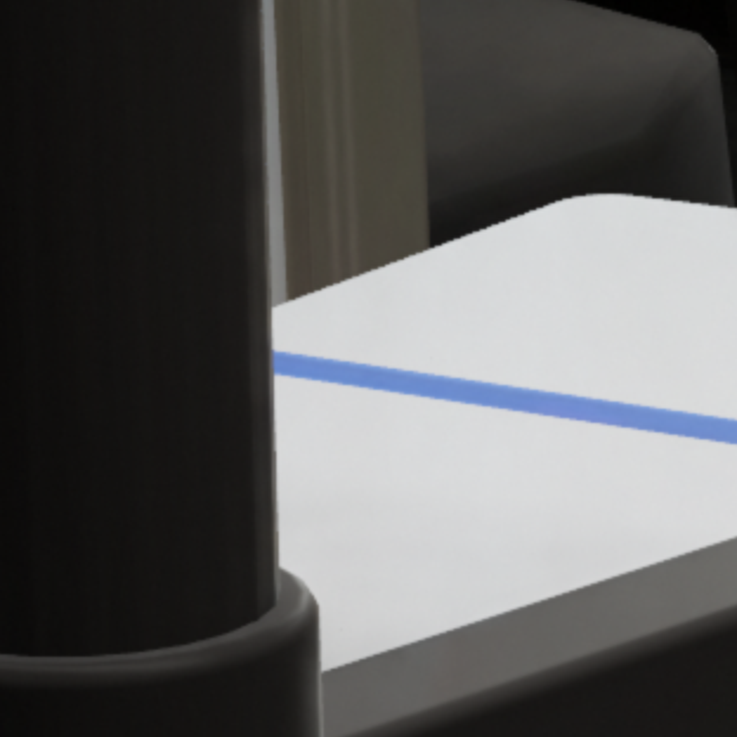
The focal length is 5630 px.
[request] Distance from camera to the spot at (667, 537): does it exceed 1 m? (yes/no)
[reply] Yes.
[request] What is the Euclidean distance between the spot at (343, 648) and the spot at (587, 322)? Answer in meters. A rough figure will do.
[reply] I'd say 0.3 m.
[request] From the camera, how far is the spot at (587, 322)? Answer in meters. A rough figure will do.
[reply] Roughly 1.8 m from the viewpoint.
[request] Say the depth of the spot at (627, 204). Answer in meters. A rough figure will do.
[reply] The spot at (627, 204) sits about 2.0 m away.
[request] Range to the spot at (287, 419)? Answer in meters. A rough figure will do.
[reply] 1.7 m from the camera.
